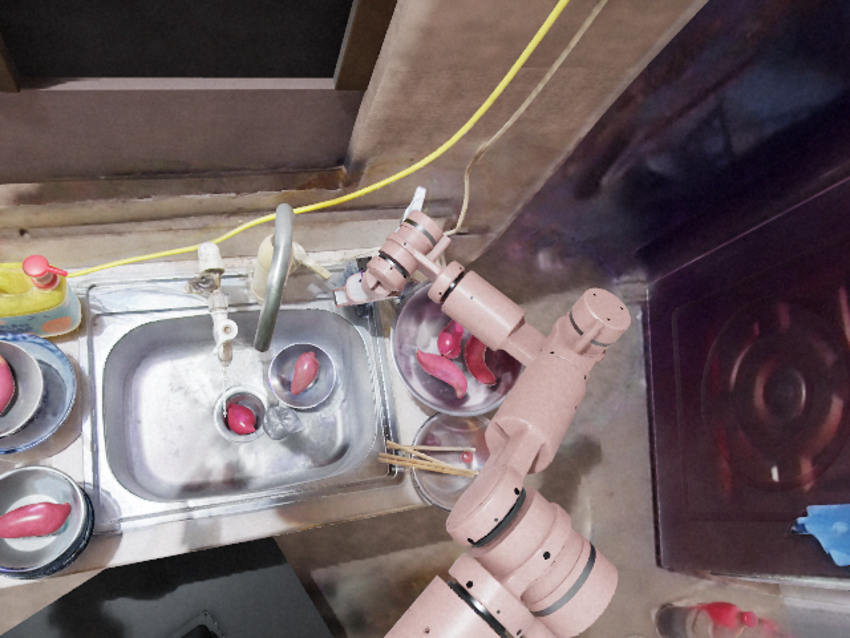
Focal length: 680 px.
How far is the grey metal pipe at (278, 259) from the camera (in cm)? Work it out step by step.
Physical size ≈ 19.1 cm
Opposite edges: (263, 352), (288, 204)
Size in pixels = √((288 − 263)² + (352 − 204)²) = 150 px
Distance = focal length × physical size / size in pixels = 680 × 19.1 / 150 = 86.6 cm
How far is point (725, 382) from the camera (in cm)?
198.1
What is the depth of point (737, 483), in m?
1.89
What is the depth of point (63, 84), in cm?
80.5
